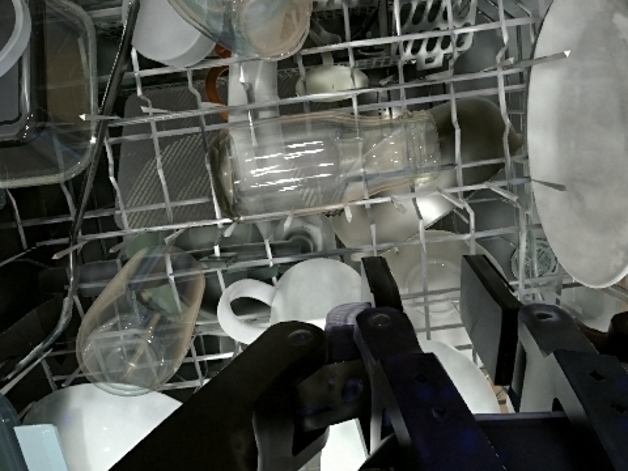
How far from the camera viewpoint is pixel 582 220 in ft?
1.293

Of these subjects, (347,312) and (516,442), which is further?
(347,312)

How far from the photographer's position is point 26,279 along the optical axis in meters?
0.486

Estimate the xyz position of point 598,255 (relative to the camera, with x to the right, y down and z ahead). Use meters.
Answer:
(0.187, 0.013, 0.362)

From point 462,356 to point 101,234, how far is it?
32.1 centimetres

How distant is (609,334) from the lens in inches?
4.84

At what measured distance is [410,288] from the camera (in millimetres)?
724

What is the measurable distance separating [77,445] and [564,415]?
40.6 cm

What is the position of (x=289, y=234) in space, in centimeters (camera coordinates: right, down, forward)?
(-2.2, -0.1, 50.5)

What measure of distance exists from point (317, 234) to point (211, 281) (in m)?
0.243

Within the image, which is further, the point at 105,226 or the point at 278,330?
the point at 105,226

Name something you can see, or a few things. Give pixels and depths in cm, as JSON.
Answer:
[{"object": "dishwasher rack", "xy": [244, 96], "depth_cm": 48.7}, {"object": "snap lid", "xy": [20, 446], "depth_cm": 38.4}]

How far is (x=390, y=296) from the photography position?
5.54 inches

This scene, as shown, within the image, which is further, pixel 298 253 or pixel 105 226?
pixel 105 226

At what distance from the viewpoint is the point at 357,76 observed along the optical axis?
605 millimetres

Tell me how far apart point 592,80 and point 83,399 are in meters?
0.431

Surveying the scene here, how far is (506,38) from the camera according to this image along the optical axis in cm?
43.3

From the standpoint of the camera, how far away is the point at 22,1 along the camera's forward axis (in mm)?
379
